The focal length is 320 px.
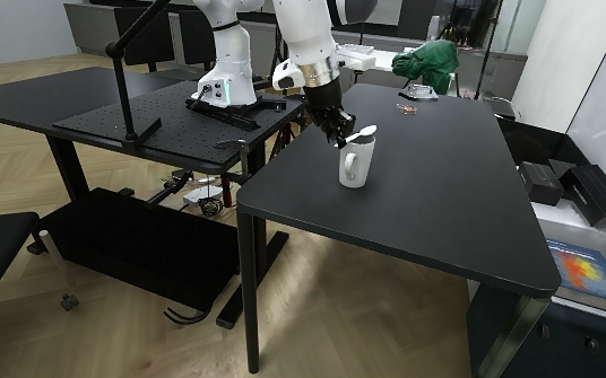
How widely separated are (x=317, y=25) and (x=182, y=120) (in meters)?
0.720

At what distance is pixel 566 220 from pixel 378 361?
2.763 feet

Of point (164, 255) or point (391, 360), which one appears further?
point (164, 255)

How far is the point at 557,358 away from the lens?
90.3 centimetres

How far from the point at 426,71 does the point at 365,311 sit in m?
1.691

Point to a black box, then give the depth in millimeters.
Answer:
(595,203), 1039 millimeters

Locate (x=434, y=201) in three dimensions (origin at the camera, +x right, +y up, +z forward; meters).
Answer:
(0.328, -0.029, 0.785)

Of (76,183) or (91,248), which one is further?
(76,183)

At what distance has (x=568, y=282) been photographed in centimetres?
87.7

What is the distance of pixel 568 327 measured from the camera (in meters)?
0.842

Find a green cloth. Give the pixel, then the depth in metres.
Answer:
(421, 60), 2.220 metres

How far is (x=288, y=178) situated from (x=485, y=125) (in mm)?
921

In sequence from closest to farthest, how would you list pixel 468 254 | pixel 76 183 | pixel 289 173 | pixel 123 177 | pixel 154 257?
1. pixel 468 254
2. pixel 289 173
3. pixel 154 257
4. pixel 76 183
5. pixel 123 177

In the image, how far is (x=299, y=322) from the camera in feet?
4.386

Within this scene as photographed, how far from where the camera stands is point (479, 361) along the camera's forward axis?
1117 millimetres

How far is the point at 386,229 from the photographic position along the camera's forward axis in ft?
2.245

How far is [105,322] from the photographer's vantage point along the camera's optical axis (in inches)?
51.29

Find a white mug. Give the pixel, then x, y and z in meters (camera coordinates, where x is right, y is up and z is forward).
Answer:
(352, 158), at (0.115, 0.073, 0.737)

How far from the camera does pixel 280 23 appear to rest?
0.508 m

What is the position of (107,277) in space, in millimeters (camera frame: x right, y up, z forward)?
(-892, -400, 1491)
